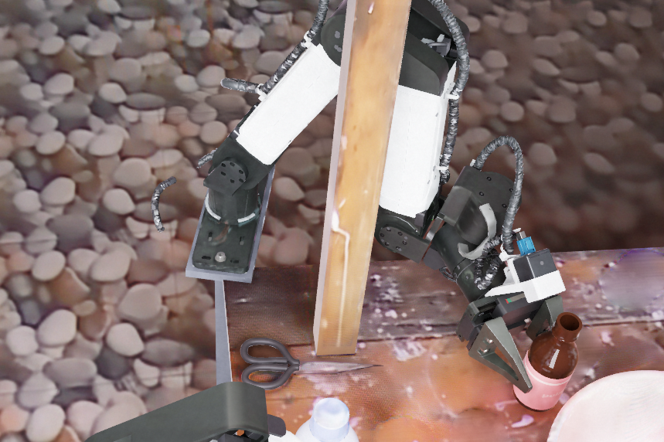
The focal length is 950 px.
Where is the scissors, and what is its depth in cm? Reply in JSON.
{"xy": [280, 364], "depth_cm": 106.4}
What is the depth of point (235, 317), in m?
1.12
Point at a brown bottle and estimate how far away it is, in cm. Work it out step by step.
Pixel: (556, 358)
Edge pixels: (528, 350), (572, 372)
Size in pixels = sqrt((572 - 528)^2 + (372 - 350)^2) = 49 px
Actual size: about 4.8 cm
Depth = focal length * actual size / size in pixels = 950 * 4.8 / 49 = 93.1 cm
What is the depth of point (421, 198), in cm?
102.2
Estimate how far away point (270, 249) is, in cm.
214.7
